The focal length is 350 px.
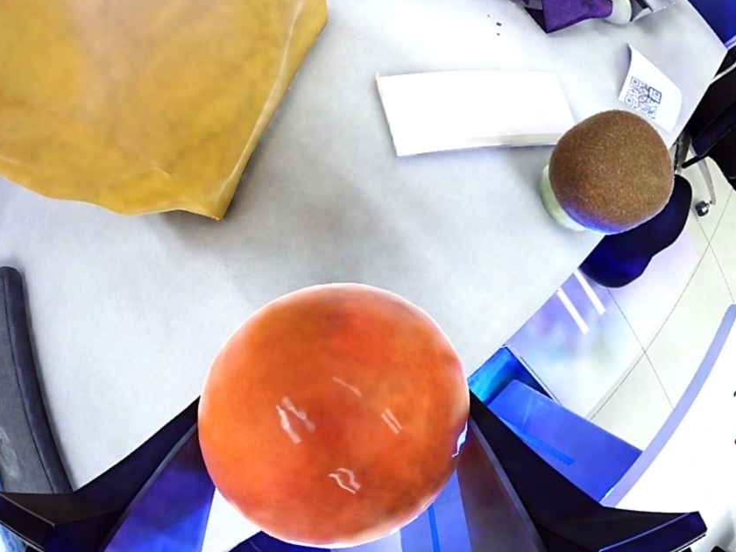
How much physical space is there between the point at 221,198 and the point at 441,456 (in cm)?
15.9

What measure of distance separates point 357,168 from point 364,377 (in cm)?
14.2

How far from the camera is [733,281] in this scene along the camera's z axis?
94.3 centimetres

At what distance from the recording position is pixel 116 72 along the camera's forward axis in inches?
2.59

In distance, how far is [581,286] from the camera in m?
0.932

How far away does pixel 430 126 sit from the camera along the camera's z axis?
18.1 cm

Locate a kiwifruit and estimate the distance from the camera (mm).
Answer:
(618,150), 117 mm

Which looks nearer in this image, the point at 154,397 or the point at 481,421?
the point at 481,421

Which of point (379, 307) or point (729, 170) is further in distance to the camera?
point (729, 170)

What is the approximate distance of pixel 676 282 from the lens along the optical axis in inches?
36.90

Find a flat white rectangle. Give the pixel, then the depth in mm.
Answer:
(521, 102), 182 mm

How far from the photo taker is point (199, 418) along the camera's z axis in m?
0.073

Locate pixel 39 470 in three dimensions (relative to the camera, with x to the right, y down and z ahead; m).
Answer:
(-0.247, 0.144, 0.147)

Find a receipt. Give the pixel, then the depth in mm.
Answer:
[661, 96], 178 mm

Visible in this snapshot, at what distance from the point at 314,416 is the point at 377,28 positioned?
229mm

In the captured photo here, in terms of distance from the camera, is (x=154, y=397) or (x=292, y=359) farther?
(x=154, y=397)

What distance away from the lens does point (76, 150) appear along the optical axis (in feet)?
0.257

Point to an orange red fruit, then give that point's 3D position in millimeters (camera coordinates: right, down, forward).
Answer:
(354, 387), at (-3, 21, 62)

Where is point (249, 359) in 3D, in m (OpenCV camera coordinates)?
(-0.025, 0.017, 0.068)

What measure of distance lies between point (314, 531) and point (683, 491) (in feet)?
1.071

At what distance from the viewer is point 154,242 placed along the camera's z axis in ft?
0.591
